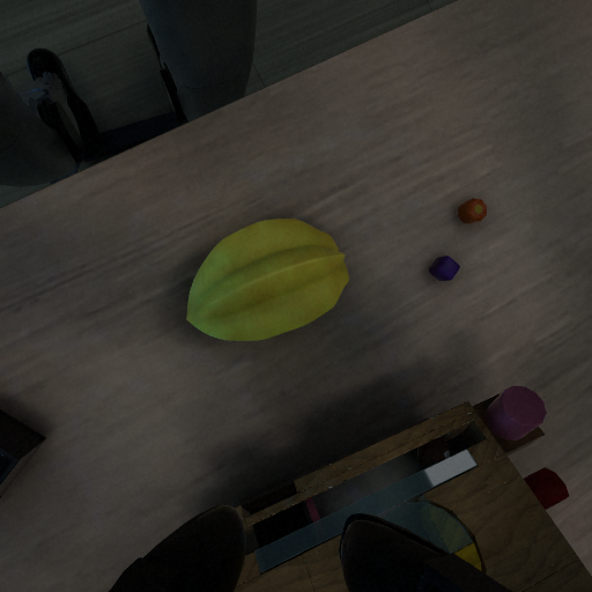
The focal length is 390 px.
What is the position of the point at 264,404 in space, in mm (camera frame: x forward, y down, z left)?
(260, 71, 21)

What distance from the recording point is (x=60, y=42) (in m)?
0.859

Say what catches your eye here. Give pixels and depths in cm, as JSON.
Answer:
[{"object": "yellow starfruit", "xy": [279, 293], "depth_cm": 21.4}, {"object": "small purple block", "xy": [450, 269], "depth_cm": 26.9}]

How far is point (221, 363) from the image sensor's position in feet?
0.836

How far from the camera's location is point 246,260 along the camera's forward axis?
0.217 metres

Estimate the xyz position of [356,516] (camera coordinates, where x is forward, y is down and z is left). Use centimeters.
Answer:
(12.1, 6.8, -1.9)

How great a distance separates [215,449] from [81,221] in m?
0.165

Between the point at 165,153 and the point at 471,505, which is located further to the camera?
the point at 165,153

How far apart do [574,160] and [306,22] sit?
886 mm

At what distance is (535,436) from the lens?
0.210 meters

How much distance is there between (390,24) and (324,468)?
1.143 metres

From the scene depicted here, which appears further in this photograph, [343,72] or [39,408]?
[343,72]

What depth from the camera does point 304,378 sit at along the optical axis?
0.265m

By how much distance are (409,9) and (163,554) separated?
1262 millimetres

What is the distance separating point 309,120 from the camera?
0.876 feet

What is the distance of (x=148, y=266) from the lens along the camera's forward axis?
247 millimetres

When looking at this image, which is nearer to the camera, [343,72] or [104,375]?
[104,375]

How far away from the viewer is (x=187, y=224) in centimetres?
25.1
